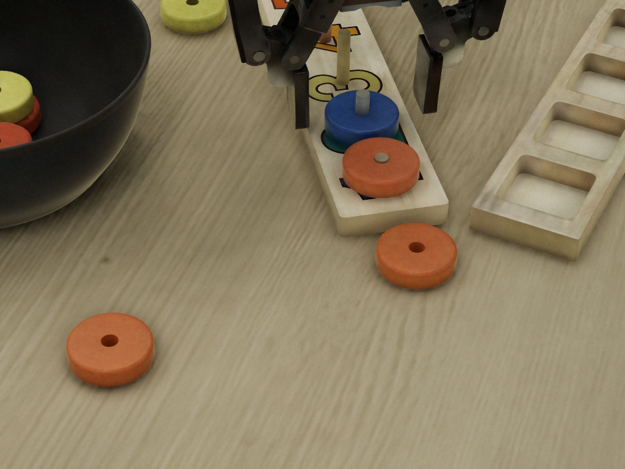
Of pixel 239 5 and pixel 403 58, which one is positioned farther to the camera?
pixel 403 58

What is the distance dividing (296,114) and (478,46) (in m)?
0.15

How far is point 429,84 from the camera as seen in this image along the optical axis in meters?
0.75

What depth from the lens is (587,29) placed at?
2.739 ft

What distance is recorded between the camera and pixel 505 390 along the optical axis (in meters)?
0.64

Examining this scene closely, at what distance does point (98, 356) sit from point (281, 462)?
0.09m

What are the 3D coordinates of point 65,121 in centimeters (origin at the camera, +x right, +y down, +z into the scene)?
(-12.7, -5.8, 78.3)

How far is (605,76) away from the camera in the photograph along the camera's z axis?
0.82 metres

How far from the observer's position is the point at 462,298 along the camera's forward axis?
68.7cm

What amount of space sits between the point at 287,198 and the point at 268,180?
17 millimetres

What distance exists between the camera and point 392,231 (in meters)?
0.71

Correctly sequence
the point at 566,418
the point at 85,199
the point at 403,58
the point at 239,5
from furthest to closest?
the point at 403,58 → the point at 85,199 → the point at 239,5 → the point at 566,418

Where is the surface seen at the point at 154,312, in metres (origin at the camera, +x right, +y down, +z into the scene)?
(-0.071, 0.035, 0.678)

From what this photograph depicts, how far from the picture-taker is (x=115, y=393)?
64.0 cm

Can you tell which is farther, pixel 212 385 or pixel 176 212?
pixel 176 212

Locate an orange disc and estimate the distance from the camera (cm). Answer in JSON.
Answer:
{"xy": [119, 336], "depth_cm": 65.2}

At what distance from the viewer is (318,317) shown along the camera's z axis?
0.68 m

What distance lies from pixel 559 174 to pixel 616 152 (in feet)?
0.10
